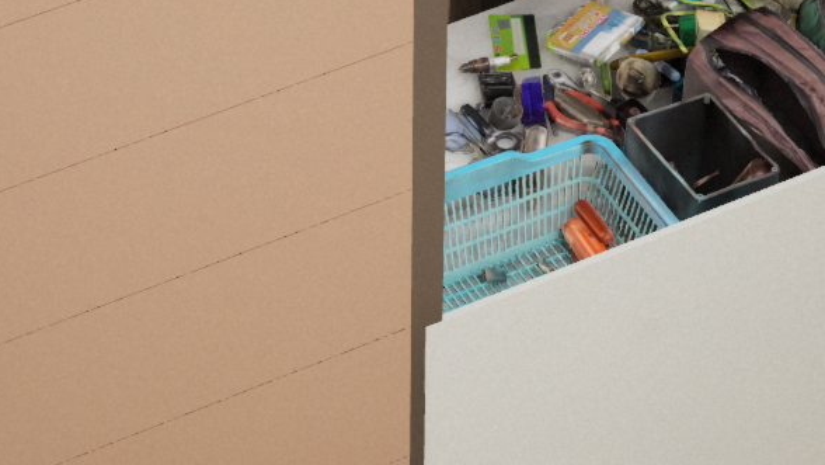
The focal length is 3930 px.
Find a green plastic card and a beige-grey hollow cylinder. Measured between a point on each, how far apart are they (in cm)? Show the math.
Green plastic card: at (522, 35), depth ~ 430.0 cm
Beige-grey hollow cylinder: at (636, 73), depth ~ 421.7 cm
Gap across the image ~ 12.4 cm
Depth gap = 430.0 - 421.7 = 8.3 cm
Straight-line distance = sqrt(gap across the image**2 + depth gap**2) = sqrt(12.4**2 + 8.3**2) = 14.9 cm
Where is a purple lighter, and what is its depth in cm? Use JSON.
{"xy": [532, 86], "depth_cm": 422.9}
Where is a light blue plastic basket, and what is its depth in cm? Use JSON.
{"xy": [522, 166], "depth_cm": 399.2}
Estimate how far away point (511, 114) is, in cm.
417.6
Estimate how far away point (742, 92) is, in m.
4.031
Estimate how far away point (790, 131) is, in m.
4.179
